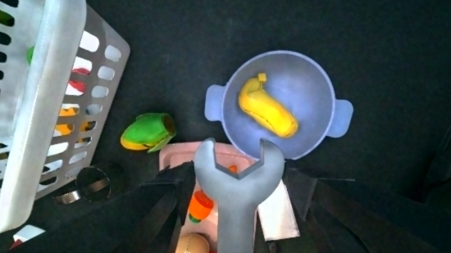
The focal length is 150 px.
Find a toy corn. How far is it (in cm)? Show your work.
Position in the image: (152, 130)
Opposite edges: (123, 139), (163, 124)
Size in the image = √((163 - 123)² + (139 - 124)²) = 43 px
Real size ≈ 5.5 cm
Distance from the camera = focal length × real size / size in the image = 150 × 5.5 / 43 = 19.2 cm
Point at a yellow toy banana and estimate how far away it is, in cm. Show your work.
Position in the image: (265, 112)
Opposite edges: (246, 82), (285, 137)
Size in the image = √((285 - 246)² + (137 - 82)²) = 67 px
Real size ≈ 8.4 cm
Distance from the camera = focal length × real size / size in the image = 150 × 8.4 / 67 = 18.8 cm
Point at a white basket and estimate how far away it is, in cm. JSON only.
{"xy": [34, 90], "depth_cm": 12.2}
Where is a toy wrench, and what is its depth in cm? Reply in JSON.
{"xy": [228, 187], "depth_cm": 7.9}
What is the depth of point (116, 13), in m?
0.215
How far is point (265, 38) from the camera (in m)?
0.204
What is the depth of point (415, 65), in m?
0.194
